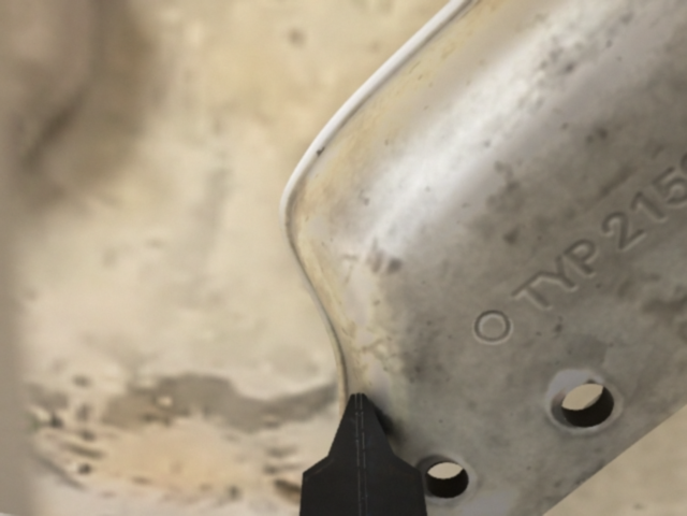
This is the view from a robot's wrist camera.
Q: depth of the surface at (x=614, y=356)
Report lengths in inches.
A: The surface at (x=614, y=356) sits about 5.3 inches away.
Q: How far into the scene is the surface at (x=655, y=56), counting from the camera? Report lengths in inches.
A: 4.5 inches from the camera.
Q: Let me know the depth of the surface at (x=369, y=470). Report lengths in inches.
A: Depth: 4.9 inches.
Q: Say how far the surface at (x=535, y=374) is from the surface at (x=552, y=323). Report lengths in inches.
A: ~0.5 inches
